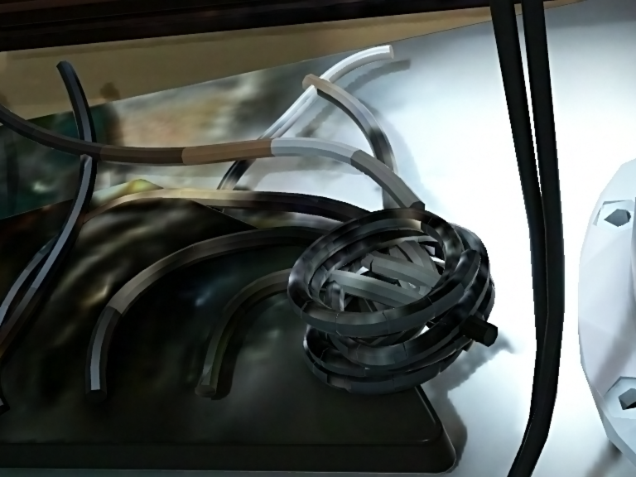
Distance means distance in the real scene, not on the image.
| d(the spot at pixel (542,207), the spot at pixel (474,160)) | 0.219 meters. |
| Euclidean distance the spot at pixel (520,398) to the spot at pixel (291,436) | 0.081 meters. |
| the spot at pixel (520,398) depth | 0.462 meters. |
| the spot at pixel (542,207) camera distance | 0.336 meters. |
